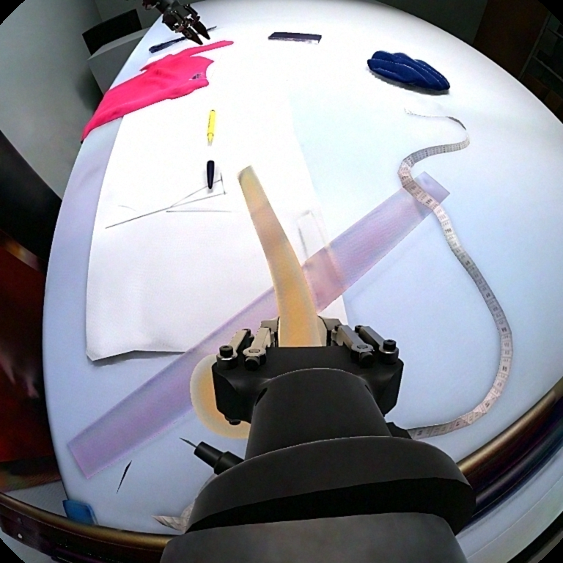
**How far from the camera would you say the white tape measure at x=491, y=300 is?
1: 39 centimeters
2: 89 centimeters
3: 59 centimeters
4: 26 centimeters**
4: 26 centimeters

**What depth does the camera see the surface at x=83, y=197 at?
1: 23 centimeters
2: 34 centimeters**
2: 34 centimeters

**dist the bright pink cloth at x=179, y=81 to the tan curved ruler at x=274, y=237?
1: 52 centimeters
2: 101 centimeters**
1: 52 centimeters

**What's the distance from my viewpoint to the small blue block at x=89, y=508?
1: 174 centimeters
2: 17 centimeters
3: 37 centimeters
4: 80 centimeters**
2: 17 centimeters

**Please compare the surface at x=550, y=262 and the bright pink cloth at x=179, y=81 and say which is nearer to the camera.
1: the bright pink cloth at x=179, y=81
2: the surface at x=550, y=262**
2: the surface at x=550, y=262

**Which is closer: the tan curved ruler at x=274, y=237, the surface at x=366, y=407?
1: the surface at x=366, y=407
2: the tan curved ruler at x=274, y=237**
1: the surface at x=366, y=407

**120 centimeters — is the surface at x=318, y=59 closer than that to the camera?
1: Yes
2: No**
1: Yes

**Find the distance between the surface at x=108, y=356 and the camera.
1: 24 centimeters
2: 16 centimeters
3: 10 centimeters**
1: 24 centimeters

